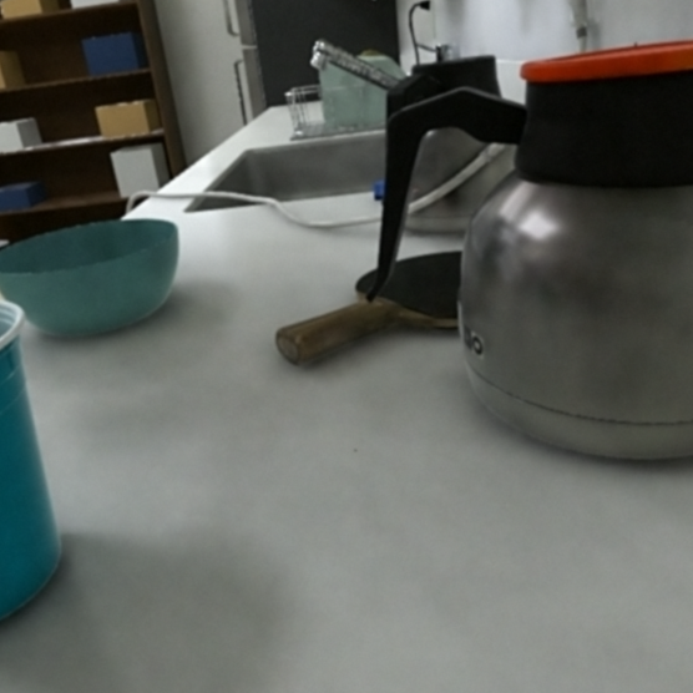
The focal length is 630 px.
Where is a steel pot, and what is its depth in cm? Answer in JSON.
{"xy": [625, 201], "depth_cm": 27.5}
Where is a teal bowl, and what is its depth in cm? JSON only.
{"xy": [77, 269], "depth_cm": 49.8}
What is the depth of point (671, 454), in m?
0.29
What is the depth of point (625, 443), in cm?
29.3
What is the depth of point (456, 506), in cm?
28.8
